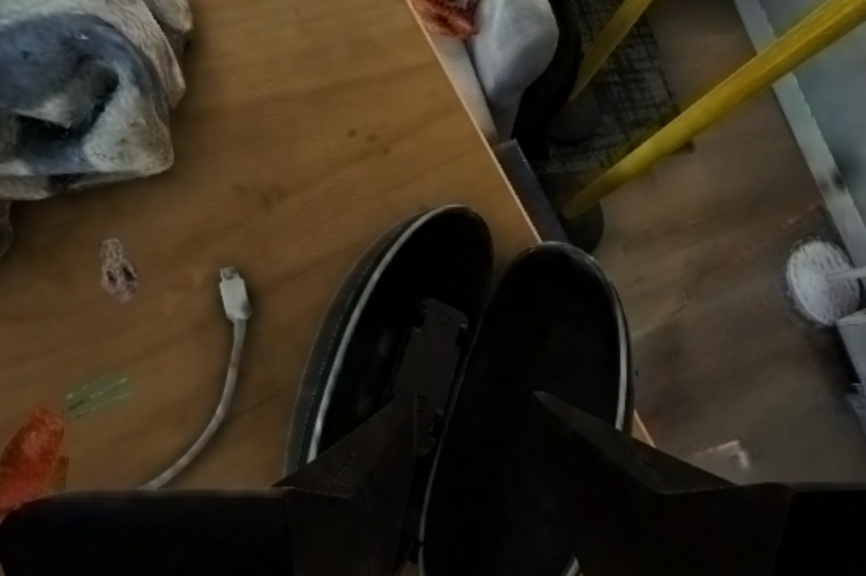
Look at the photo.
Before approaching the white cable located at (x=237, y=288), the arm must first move 10 cm to the left and 3 cm up.
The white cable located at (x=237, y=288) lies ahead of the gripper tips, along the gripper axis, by 6 cm.
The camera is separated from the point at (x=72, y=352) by 15 cm.
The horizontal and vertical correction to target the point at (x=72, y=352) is 16 cm to the left and 0 cm up.
